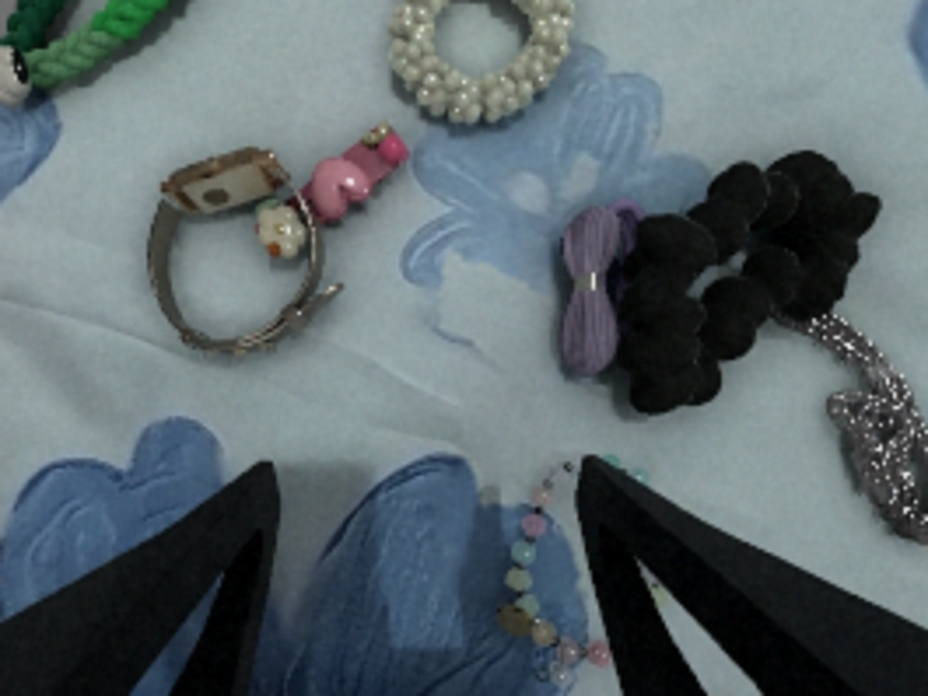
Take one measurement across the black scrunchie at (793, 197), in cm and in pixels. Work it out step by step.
Real span ≈ 8.6 cm
Edges: (616, 353), (850, 181)
Span in pixels = √((850 - 616)² + (353 - 181)²) = 290 px
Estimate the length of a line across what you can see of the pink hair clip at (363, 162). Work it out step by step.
Real span ≈ 3.5 cm
Edges: (315, 203), (395, 136)
Span in pixels = √((395 - 315)² + (203 - 136)²) = 104 px
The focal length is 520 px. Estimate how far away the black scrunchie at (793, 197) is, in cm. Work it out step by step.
Distance from the camera = focal length × real span / span in pixels = 520 × 8.6 / 290 = 15.4 cm
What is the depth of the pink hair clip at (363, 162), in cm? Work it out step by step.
Distance from the camera = focal length × real span / span in pixels = 520 × 3.5 / 104 = 17.5 cm
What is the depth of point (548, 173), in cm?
18.2
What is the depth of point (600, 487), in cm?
10.2
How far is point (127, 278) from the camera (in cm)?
18.2
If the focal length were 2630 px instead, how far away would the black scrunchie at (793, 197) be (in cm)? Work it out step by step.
Distance from the camera = focal length × real span / span in pixels = 2630 × 8.6 / 290 = 78.0 cm
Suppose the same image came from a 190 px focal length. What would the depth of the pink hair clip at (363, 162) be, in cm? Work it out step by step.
Distance from the camera = focal length × real span / span in pixels = 190 × 3.5 / 104 = 6.4 cm
